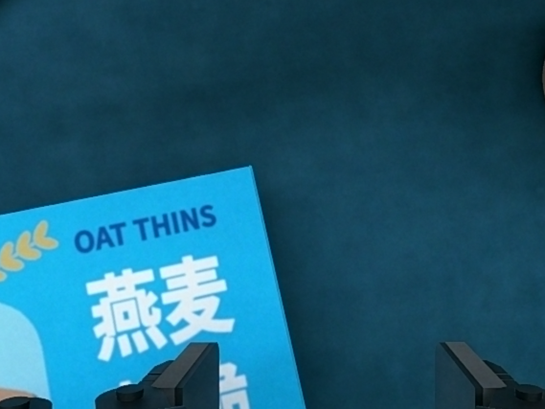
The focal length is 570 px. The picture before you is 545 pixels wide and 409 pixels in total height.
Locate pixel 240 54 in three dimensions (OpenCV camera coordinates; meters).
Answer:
(-0.014, -0.067, 0.254)

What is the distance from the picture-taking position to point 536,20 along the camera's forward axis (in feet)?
0.868

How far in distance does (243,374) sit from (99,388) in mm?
46

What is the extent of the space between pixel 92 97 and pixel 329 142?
10.3 centimetres

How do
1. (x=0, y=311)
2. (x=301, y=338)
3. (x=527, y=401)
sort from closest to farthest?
1. (x=527, y=401)
2. (x=0, y=311)
3. (x=301, y=338)

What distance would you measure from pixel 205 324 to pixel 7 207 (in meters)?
0.104

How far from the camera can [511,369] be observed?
0.239 meters

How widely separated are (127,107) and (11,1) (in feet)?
0.221

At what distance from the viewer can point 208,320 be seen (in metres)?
0.192

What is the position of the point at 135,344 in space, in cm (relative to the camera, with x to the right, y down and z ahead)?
(-4.4, 4.6, 19.0)

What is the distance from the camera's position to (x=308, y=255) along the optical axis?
24.3cm

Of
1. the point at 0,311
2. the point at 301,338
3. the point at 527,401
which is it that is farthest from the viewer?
the point at 301,338

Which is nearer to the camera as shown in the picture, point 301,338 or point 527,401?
point 527,401

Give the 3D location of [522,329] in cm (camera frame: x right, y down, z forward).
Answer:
(11.1, 5.6, 24.2)

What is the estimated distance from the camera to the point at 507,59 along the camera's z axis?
26.1 cm

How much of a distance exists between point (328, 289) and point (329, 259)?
13 mm

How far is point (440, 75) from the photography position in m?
0.258

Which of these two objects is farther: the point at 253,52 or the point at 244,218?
the point at 253,52

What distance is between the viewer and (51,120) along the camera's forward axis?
24.6cm

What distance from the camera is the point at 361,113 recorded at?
0.830 ft

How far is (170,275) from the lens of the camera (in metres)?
0.194

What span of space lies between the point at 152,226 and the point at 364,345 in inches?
4.09
